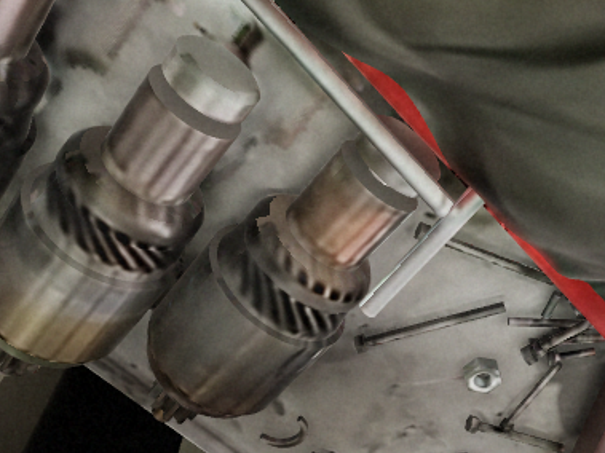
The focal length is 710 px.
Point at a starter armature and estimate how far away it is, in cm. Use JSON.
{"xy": [283, 262], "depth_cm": 22.9}
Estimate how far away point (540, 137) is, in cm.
9.7
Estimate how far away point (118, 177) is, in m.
0.22
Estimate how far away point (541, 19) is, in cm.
6.8
